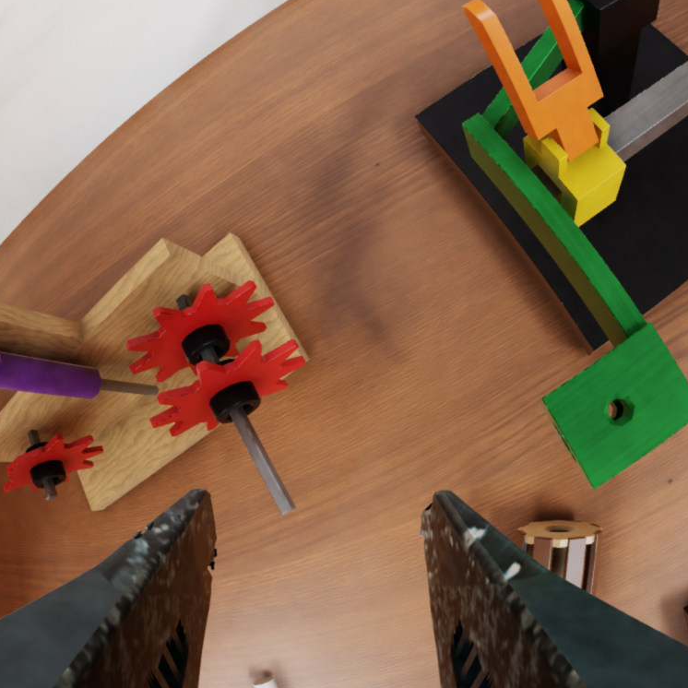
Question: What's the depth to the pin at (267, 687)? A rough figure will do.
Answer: 10 inches.

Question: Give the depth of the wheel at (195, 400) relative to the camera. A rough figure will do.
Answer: 9 inches.

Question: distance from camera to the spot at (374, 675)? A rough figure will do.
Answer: 10 inches.

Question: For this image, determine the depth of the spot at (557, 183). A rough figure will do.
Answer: 5 inches.

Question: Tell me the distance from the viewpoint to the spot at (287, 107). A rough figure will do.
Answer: 13 inches.

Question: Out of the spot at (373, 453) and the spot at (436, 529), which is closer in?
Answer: The spot at (436, 529).

